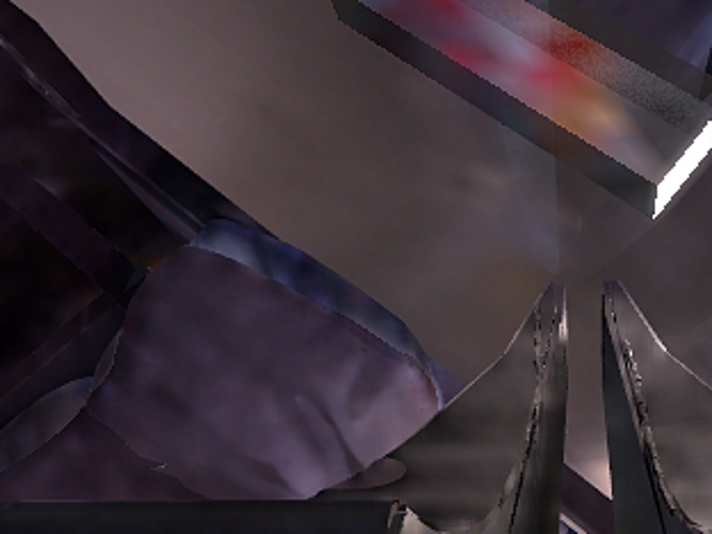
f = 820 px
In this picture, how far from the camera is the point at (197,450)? ~27.9 in
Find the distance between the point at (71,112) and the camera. ~33.4 in
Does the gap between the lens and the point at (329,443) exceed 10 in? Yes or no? yes
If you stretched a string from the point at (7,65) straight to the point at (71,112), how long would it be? ~3.6 in
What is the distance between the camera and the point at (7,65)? ~34.9 in
